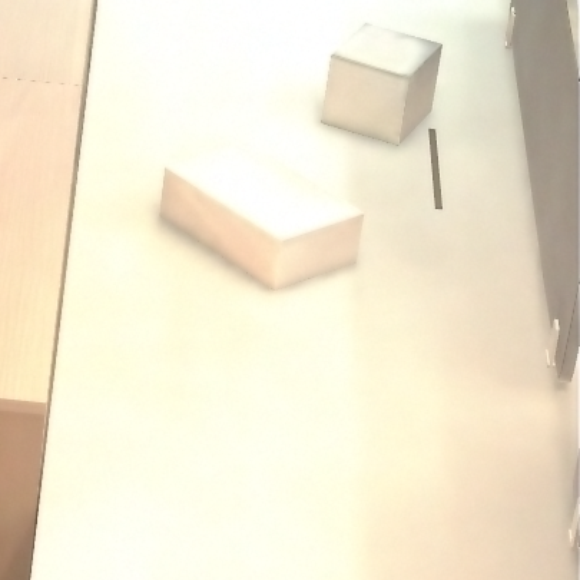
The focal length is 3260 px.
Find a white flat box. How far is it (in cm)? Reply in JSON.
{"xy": [300, 245], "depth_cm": 457.1}
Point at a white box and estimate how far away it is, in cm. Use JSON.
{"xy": [360, 88], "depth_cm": 497.8}
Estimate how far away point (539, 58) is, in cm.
495.3
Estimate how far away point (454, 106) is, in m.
5.128
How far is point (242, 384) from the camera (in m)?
4.366
